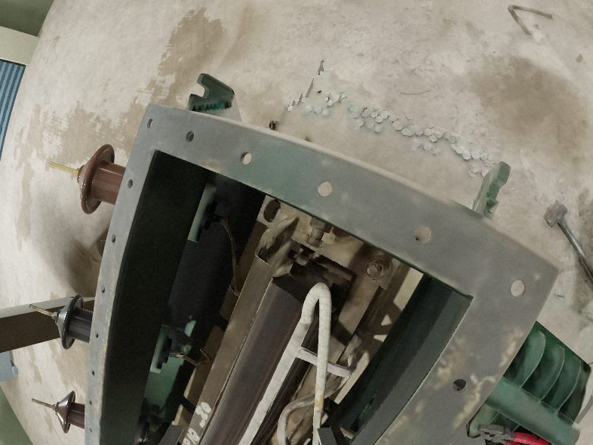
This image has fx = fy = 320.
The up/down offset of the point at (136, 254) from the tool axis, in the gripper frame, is 0.105 m up.
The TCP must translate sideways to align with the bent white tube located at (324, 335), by 0.064 m to the right.
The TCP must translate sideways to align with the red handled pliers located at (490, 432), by 0.322 m to the right.
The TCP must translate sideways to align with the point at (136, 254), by 0.135 m to the left.
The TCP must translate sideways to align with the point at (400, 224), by 0.087 m to the right.
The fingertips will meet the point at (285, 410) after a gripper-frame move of 0.031 m to the right, 0.080 m down and 0.186 m forward.
